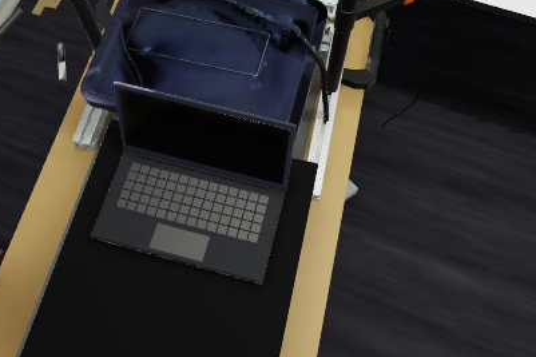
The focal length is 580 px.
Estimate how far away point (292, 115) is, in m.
1.012
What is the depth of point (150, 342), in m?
0.883
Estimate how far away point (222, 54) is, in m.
1.088
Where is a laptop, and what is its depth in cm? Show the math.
Position in the image: (178, 173)
Endpoints: (118, 165), (281, 205)
Span in the image = √((281 − 118)² + (205 − 165)²) = 168 px
Physical span ≈ 28.8 cm
Distance = focal length × physical span ÷ span in the image = 580 × 28.8 ÷ 168 = 99.4 cm
